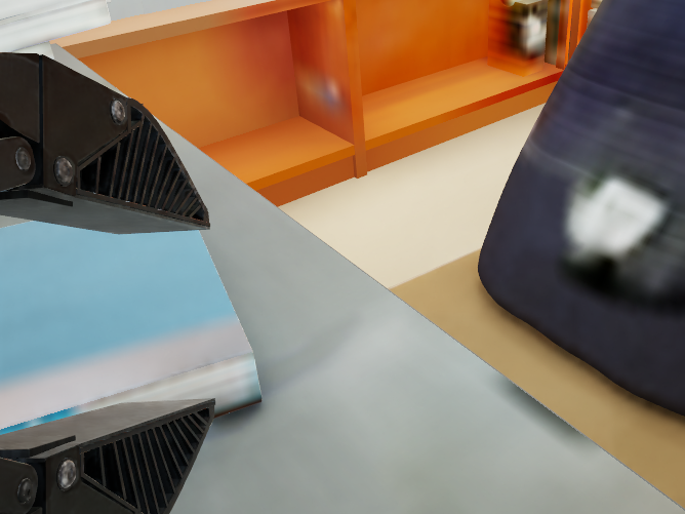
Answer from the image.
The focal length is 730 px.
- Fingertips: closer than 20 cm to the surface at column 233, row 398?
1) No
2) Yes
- 2
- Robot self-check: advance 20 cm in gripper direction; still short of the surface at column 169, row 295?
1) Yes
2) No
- 2
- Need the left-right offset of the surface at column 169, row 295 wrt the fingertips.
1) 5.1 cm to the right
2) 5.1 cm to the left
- 2
